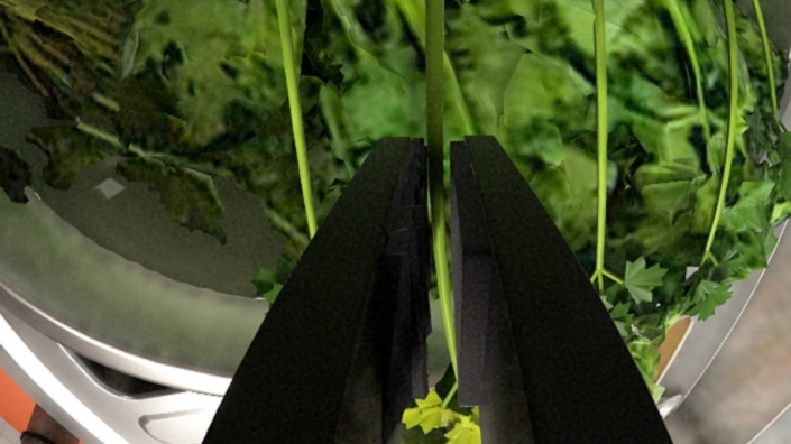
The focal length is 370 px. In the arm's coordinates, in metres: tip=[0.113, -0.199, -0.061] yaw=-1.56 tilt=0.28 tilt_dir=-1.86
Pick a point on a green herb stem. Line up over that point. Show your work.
Green herb stem: at (295, 107)
Where the gripper would land: (409, 150)
Offset right in the image ≈ -0.032 m
Offset up in the image ≈ 0.018 m
Image right, in the arm's axes = (cos(yaw), sin(yaw)) = (cos(-1.56), sin(-1.56)) = (0.011, -1.000)
Image up, in the arm's axes = (-sin(yaw), cos(yaw)) = (1.000, 0.011)
Move = offset right · image right + offset up · image up = -0.032 · (0.011, -1.000) + 0.018 · (1.000, 0.011) = (0.018, 0.032) m
Goal = tip + move = (0.113, -0.199) + (0.018, 0.032) = (0.131, -0.167) m
Length of the move = √(0.018² + 0.032²) = 0.037 m
Already lined up (within 0.02 m)? 0.037 ≥ 0.02, so no
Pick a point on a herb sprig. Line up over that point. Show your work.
Herb sprig: at (642, 289)
Where the gripper would land: (409, 150)
Offset right in the image ≈ 0.068 m
Offset up in the image ≈ -0.038 m
Image right, in the arm's axes = (cos(yaw), sin(yaw)) = (cos(-1.56), sin(-1.56)) = (0.011, -1.000)
Image up, in the arm's axes = (-sin(yaw), cos(yaw)) = (1.000, 0.011)
Move = offset right · image right + offset up · image up = 0.068 · (0.011, -1.000) + (-0.038) · (1.000, 0.011) = (-0.037, -0.068) m
Goal = tip + move = (0.113, -0.199) + (-0.037, -0.068) = (0.076, -0.267) m
Length of the move = √((-0.037)² + (-0.068)²) = 0.077 m
Already lined up (within 0.02 m)? 0.077 ≥ 0.02, so no
